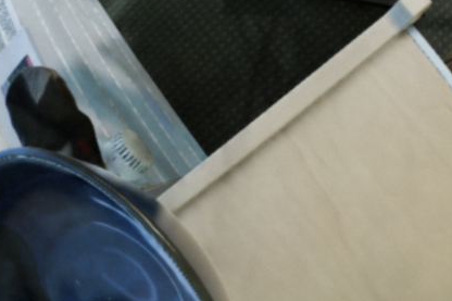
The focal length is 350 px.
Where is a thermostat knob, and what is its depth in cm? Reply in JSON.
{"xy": [127, 143], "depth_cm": 40.8}
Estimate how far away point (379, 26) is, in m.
0.252
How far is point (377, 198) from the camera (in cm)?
25.2
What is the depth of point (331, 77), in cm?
25.8
